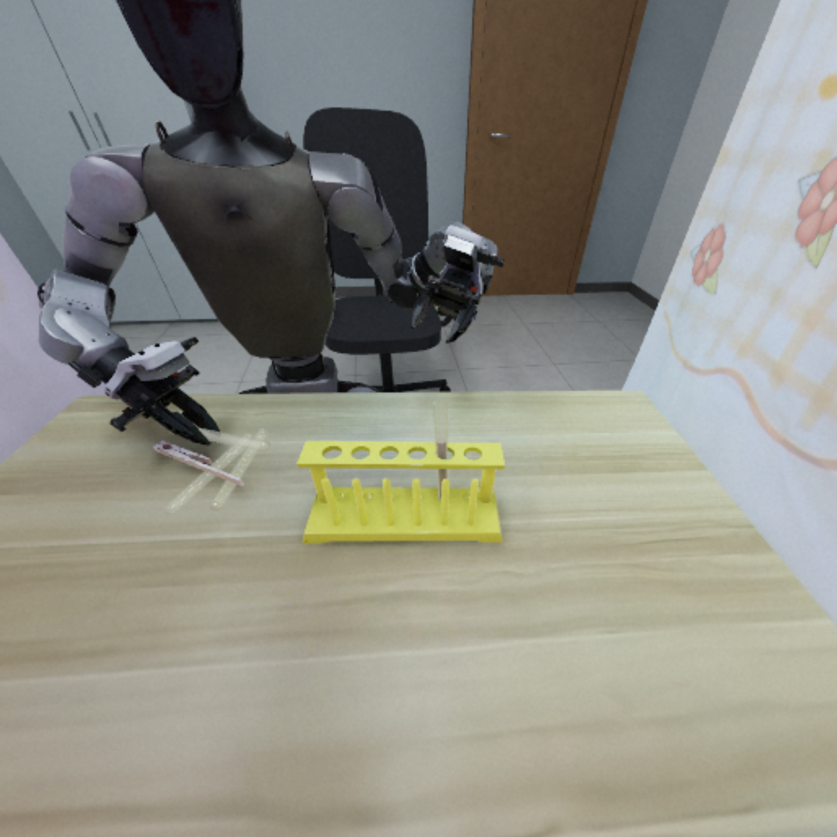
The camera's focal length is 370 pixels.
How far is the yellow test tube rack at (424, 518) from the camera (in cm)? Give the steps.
Real size ≈ 21.7 cm
Opposite edges: (316, 492), (495, 492)
Apparent size = 495 - 316 = 179 px
Depth = focal length × real size / apparent size = 370 × 21.7 / 179 = 44.9 cm
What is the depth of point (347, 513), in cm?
45.0
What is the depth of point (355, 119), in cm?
134.4
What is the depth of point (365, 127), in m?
1.361
